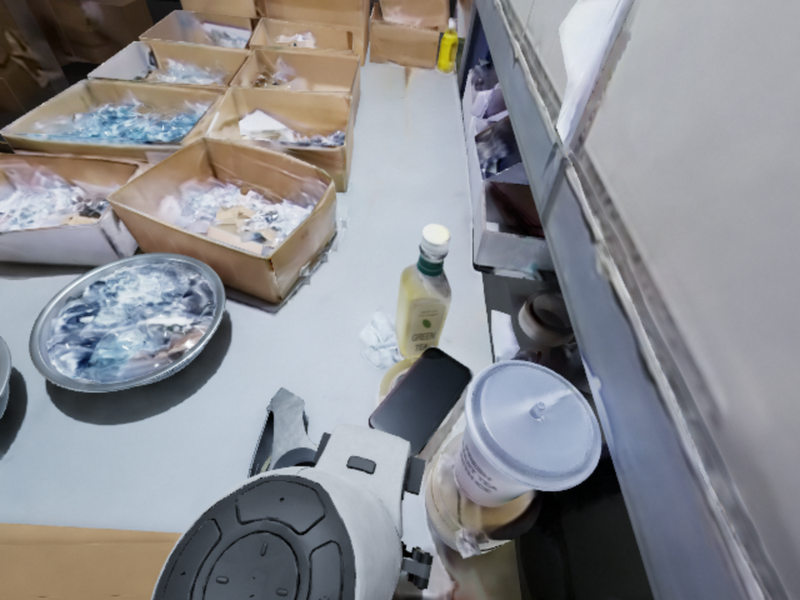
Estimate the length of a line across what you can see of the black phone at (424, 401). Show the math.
Physical span: about 8.3 cm
Opposite edges: (397, 382), (446, 416)
Span in pixels = sqrt((446 - 397)^2 + (416 - 382)^2) = 60 px
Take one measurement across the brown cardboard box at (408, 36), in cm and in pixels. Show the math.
Physical span: about 25.4 cm
Opposite edges: (370, 32), (438, 40)
Span in pixels = sqrt((438 - 370)^2 + (40 - 32)^2) = 68 px
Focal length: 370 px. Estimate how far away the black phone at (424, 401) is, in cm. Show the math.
Distance = focal length * physical span / span in pixels = 370 * 8.3 / 60 = 51.2 cm
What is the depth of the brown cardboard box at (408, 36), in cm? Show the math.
Distance = focal length * physical span / span in pixels = 370 * 25.4 / 68 = 138.2 cm
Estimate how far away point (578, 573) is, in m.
0.432
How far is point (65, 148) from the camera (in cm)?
75.3
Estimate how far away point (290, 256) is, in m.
0.648
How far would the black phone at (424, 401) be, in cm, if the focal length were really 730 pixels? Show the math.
Distance = focal length * physical span / span in pixels = 730 * 8.3 / 60 = 101.0 cm
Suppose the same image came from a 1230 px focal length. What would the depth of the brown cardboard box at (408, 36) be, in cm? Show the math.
Distance = focal length * physical span / span in pixels = 1230 * 25.4 / 68 = 459.4 cm
